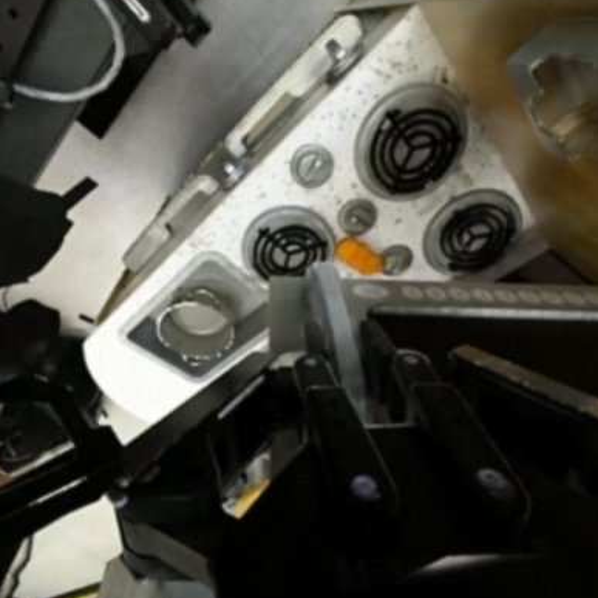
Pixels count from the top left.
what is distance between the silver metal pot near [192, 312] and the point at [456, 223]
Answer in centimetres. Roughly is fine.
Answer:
46 cm
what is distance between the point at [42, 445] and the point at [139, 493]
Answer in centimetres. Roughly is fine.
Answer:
139 cm
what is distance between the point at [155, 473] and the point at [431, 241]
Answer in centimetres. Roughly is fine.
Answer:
51 cm
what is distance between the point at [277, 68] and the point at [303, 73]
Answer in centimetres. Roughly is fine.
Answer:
44 cm
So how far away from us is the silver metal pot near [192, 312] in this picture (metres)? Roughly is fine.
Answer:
0.66 m
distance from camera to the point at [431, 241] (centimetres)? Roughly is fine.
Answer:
52 cm
